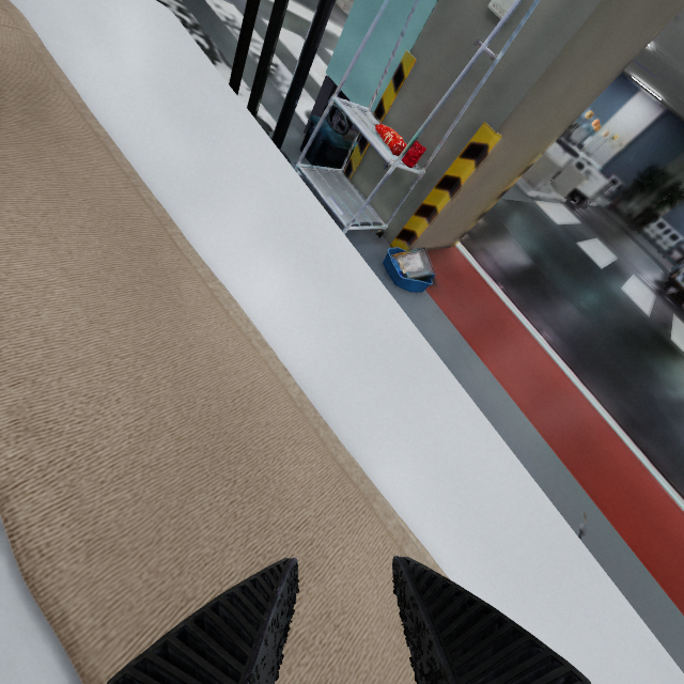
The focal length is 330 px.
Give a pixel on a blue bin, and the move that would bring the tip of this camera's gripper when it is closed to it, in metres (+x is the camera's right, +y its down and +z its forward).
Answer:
(388, 266), offset (0.268, -0.511, 1.819)

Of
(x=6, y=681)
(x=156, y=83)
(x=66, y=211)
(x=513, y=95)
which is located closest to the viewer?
(x=6, y=681)

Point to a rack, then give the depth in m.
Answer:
(358, 213), 1.771 m

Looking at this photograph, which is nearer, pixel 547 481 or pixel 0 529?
pixel 0 529

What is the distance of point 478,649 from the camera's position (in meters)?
0.071

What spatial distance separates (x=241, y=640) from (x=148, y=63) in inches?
22.12

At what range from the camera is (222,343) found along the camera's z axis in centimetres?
23.8

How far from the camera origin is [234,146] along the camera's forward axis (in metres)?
0.394

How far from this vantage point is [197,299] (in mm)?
247

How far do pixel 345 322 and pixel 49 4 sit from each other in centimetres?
48.8

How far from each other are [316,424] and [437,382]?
153mm

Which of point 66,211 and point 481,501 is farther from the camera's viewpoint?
point 481,501

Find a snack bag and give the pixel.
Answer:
[397,146]

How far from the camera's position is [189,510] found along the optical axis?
0.174 m

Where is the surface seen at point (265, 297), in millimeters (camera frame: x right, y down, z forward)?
(-66, -38, 287)

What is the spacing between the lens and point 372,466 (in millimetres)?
247

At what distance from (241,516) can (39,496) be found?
9.1 centimetres

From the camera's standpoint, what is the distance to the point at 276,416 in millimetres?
227

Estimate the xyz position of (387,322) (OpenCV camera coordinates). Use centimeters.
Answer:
(4.8, -2.1, 35.2)

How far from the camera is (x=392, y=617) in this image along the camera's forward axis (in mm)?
193
